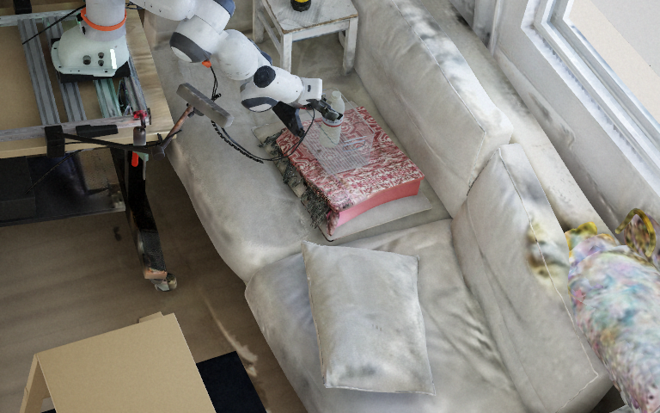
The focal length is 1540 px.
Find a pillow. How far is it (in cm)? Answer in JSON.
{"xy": [376, 341], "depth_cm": 429.8}
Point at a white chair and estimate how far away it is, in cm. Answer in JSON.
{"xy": [299, 24], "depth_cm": 496.8}
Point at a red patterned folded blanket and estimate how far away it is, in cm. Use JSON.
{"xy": [351, 197], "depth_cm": 466.1}
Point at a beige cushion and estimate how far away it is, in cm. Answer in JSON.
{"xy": [380, 212], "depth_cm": 475.8}
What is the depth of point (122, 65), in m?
4.535
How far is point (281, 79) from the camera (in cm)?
448.5
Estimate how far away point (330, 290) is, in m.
4.458
